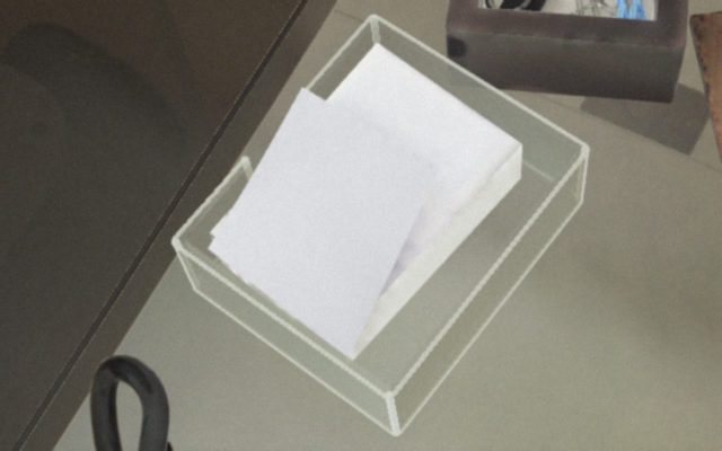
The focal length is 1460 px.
Query: In this image, is the spot at (401, 127) over 20 centimeters away from the camera?
(1) Yes
(2) No
Result: (1)
Query: distance the black scissors at (133, 377) and the white note sheet at (302, 208)
(1) 25.0 centimeters
(2) 11.9 centimeters
(3) 52.3 centimeters
Result: (2)
Query: What's the depth of the white note sheet at (302, 208) in this frame?
(1) 45.8 centimeters
(2) 24.7 centimeters
Result: (1)
Query: how far away is the clear note holder at (390, 403) from the camera in this shot
(1) 44.6 centimeters
(2) 31.4 centimeters
Result: (1)
Query: Need the closer of the spot at (382, 254) and the black scissors at (133, 377) to the camera.
(1) the spot at (382, 254)
(2) the black scissors at (133, 377)
Result: (2)
